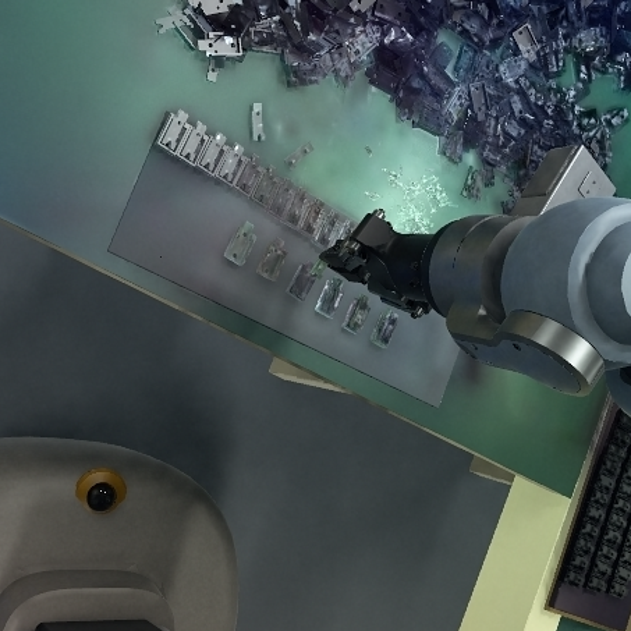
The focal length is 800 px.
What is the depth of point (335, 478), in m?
1.619
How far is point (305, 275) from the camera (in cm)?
73.9
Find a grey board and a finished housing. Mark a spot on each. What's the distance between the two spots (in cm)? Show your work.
Grey board: pixel (195, 236), depth ≈ 69.0 cm
Finished housing: pixel (328, 224), depth ≈ 74.1 cm
Gap in the image plane ≈ 12.1 cm
Depth gap = 74.1 − 69.0 = 5.1 cm
Distance = √(gap in the image plane² + depth gap²) = √(12.1² + 5.1²) = 13.1 cm
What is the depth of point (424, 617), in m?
1.748
